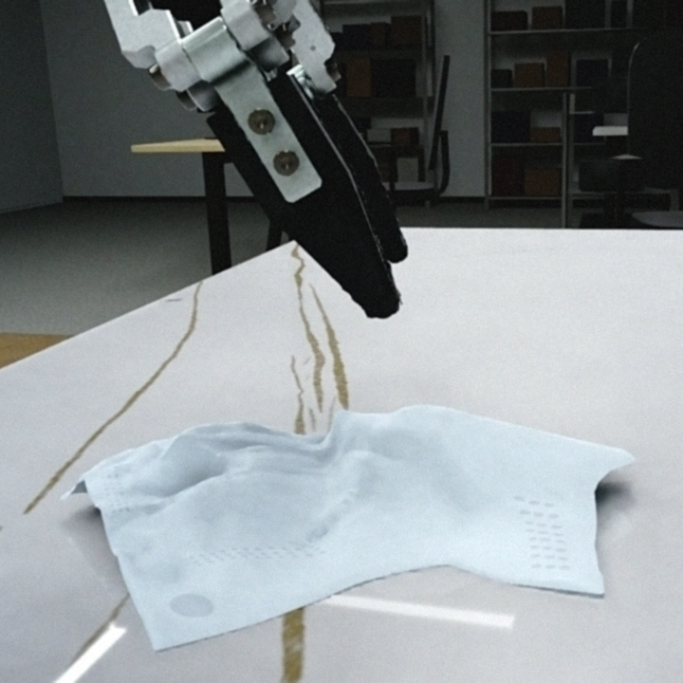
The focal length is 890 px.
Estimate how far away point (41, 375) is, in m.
0.43
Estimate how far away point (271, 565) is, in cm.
23.5
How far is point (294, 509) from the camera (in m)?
0.25
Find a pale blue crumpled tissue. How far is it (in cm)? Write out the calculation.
Pixel: (424, 473)
Edges: (110, 546), (597, 484)
Span in pixels = √((597 − 110)² + (546 − 484)²) = 491 px
Physical span ≈ 13.8 cm
Depth = focal length × physical span ÷ span in pixels = 890 × 13.8 ÷ 491 = 25.0 cm
